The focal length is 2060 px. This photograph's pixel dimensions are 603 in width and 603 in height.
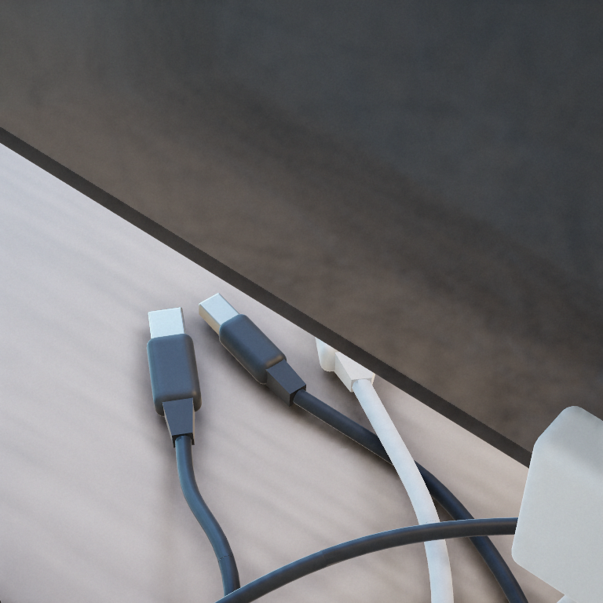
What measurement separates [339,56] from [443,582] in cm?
19.8

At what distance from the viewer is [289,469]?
50.9 centimetres

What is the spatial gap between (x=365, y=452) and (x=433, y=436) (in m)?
0.018

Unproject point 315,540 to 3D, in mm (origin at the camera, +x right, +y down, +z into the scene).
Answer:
(3, 57, 495)

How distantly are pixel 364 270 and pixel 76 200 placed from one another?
22.2 cm

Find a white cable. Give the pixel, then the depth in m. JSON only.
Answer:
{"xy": [400, 454], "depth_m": 0.499}

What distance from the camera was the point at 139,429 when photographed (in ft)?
1.689

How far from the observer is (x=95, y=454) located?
50.9cm

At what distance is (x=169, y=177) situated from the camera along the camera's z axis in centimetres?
38.4

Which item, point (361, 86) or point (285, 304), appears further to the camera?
point (285, 304)

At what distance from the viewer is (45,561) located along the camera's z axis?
488mm

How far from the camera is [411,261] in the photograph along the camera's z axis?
33.6 cm

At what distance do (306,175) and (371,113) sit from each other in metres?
0.035

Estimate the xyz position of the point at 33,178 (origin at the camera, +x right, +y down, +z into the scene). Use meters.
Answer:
(-0.074, -0.034, 0.569)

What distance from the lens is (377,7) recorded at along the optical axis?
0.939ft

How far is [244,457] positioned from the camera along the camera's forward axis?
511 mm

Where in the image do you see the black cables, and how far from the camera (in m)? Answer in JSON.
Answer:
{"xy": [268, 365], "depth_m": 0.520}

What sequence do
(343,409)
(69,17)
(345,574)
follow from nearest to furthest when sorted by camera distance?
(69,17), (345,574), (343,409)

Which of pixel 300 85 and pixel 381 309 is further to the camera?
pixel 381 309
